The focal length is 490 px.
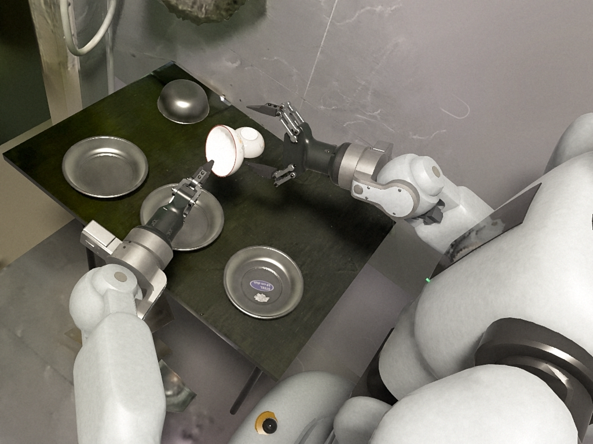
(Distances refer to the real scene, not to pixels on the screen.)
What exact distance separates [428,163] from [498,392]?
431 mm

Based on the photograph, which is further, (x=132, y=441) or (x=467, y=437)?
(x=132, y=441)

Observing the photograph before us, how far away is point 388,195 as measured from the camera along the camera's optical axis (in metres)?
0.70

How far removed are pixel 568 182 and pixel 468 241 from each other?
0.392 feet

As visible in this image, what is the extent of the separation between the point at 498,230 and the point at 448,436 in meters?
0.23

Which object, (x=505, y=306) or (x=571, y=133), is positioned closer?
(x=505, y=306)

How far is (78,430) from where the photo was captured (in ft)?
1.85

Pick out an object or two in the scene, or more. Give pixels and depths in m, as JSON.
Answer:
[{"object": "steel bowl", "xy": [180, 104], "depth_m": 1.150}, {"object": "small steel plate", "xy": [274, 274], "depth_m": 1.008}, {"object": "white bowl", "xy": [222, 142], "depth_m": 0.866}, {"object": "white hose", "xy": [90, 47], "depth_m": 1.251}]

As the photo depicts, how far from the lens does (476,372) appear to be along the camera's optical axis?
368 millimetres

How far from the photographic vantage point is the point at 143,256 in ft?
2.33

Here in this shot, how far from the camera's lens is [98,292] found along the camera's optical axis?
66.5 centimetres

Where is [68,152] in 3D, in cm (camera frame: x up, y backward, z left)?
(14.2, -100.9, 46.7)

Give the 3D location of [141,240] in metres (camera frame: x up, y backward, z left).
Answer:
(-0.027, -0.717, 0.226)

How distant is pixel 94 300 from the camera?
65.7 centimetres

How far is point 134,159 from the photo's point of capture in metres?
1.07

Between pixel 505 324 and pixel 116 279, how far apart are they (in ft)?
1.64

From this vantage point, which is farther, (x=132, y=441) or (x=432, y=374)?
(x=432, y=374)

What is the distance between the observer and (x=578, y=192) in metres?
0.44
